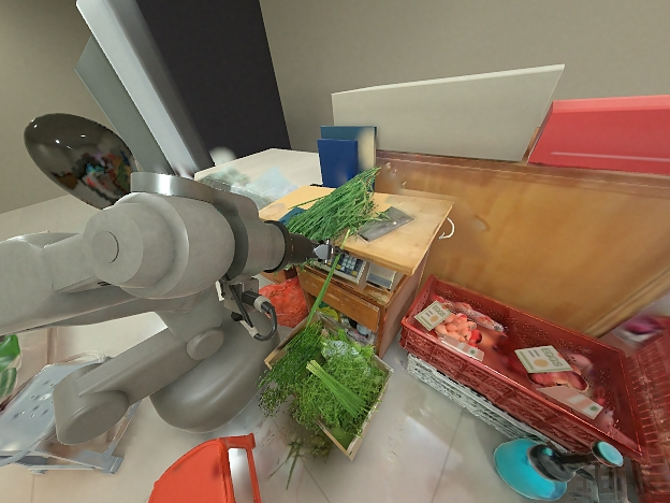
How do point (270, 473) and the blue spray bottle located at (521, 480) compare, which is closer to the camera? The blue spray bottle located at (521, 480)
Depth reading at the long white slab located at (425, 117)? 71 cm
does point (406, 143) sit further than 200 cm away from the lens No
